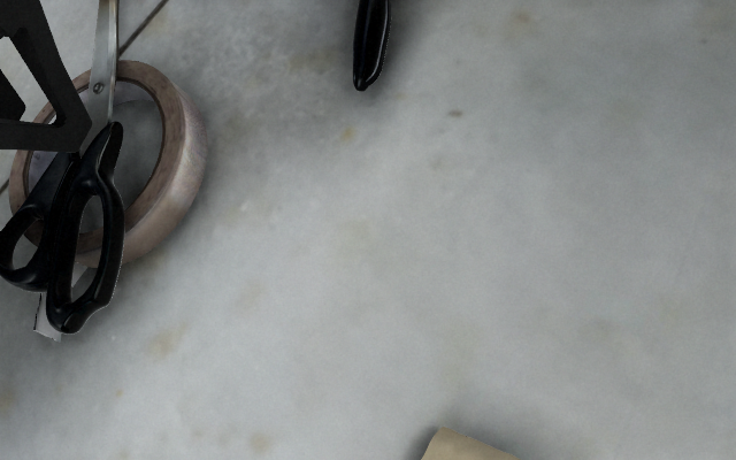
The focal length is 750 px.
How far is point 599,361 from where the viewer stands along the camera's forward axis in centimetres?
25.1

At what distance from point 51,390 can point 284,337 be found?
116 mm

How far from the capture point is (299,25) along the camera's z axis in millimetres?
349

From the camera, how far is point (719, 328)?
0.789ft

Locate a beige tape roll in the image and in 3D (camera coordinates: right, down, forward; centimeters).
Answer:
[166, 182], at (-8.6, -2.0, 32.1)

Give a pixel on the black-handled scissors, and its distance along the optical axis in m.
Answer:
[84,168], 0.328 m

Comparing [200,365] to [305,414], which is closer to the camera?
[305,414]

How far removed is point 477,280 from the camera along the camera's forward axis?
276 millimetres

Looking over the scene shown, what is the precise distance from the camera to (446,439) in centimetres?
24.1

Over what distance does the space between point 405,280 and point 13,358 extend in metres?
0.193

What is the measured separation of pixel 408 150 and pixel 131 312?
0.141 m

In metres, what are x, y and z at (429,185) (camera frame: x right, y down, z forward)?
(0.024, -0.017, 0.296)

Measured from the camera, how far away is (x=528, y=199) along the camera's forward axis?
0.279m

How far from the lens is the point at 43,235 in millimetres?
323

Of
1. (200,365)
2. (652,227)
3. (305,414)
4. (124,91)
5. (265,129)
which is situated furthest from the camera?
(124,91)

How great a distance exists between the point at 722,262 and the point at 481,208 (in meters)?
0.085

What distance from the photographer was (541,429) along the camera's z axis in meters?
0.251

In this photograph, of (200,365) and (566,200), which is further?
(200,365)

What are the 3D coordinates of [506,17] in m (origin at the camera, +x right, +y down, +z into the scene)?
(0.057, -0.087, 0.308)
